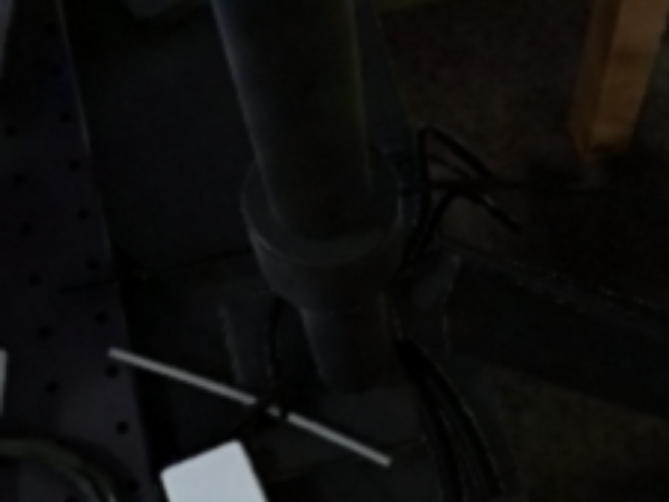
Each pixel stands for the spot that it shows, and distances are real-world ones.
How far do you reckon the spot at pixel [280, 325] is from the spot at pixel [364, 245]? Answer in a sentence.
I'd say 17.4cm.
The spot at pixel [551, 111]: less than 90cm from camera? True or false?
False.
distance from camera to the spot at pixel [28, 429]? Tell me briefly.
Approximately 53.9cm.
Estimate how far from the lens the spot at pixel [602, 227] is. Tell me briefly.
Estimated at 135.4cm.
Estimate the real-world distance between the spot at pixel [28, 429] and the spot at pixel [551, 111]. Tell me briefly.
~97.3cm
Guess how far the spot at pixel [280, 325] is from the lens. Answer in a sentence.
The depth is 54.9cm.
